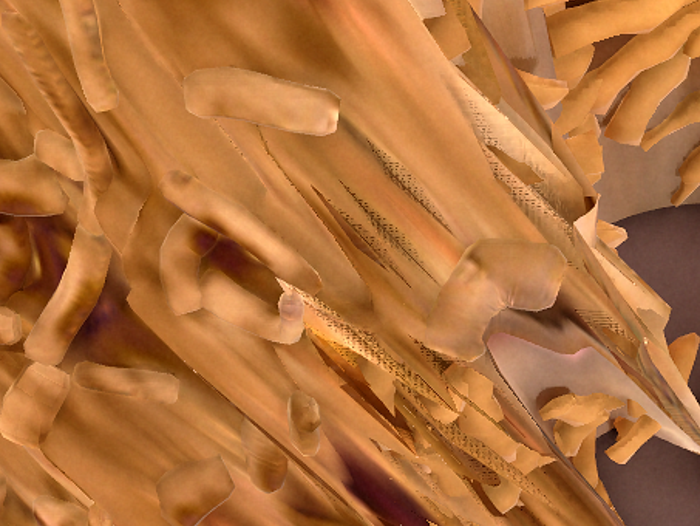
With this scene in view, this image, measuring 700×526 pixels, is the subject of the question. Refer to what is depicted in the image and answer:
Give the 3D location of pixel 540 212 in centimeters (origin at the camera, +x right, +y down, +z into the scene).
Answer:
(5.5, -1.4, 27.9)

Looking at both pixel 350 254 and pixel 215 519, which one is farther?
pixel 215 519

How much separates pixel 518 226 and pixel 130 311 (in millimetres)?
127

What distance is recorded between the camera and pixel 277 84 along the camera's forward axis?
9.07 inches

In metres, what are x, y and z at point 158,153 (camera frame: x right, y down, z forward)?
(-0.052, -0.030, 0.265)

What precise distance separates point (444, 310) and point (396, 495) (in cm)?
8.0

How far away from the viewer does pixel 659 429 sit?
1.136 ft

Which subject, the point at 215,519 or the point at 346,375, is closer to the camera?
the point at 346,375

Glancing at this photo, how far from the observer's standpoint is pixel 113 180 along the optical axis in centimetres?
27.8

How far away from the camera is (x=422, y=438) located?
12.29 inches

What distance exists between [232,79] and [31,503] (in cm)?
21.7

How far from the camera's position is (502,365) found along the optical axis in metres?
0.291

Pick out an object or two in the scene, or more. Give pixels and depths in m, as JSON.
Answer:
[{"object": "light tan strip", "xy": [322, 107], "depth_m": 0.231}]

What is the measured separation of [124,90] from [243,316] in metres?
0.069

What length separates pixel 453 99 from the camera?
23.9cm

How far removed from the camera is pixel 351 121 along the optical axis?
24.2cm

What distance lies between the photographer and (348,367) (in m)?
0.275

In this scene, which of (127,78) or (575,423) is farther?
(575,423)
